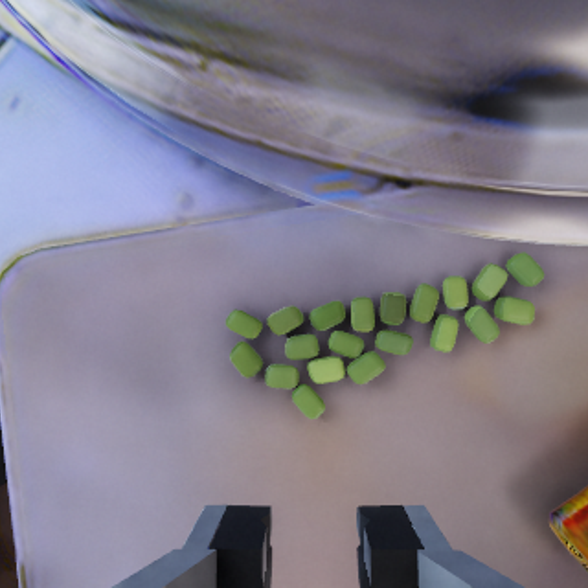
Distance from the claw tips to pixel (283, 348) is estimated at 5.7 centimetres.
The horizontal and vertical correction to target pixel (491, 344) is 6.3 centimetres right and 4.0 centimetres up.
Along the gripper's pointing direction, pixel (491, 344) lies ahead of the fingertips by 4.0 centimetres.
